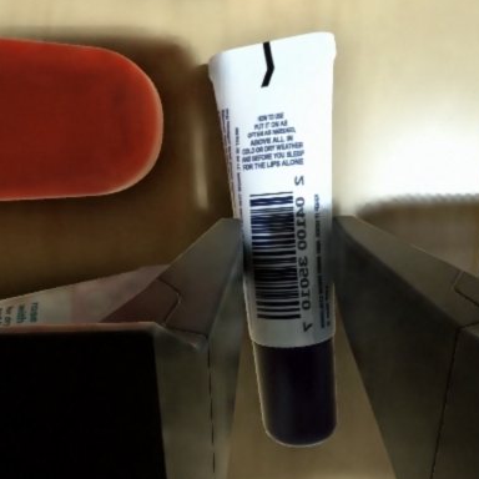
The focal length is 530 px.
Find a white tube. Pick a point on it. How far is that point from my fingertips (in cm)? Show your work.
Where the fingertips would meet: at (279, 241), depth: about 11.2 cm
White tube: at (287, 132), depth: about 10.7 cm
Ahead = object depth - fingertip depth = 10.7 - 11.2 = -0.5 cm
Right of the fingertips: about 0.1 cm
Down from the fingertips: about -2.2 cm
Straight-line distance = sqrt(ahead^2 + right^2 + down^2) = sqrt((-0.5)^2 + 0.1^2 + (-2.2)^2) = 2.3 cm
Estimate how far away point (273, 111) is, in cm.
10.9
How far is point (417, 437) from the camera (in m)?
0.072
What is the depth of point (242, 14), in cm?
13.4
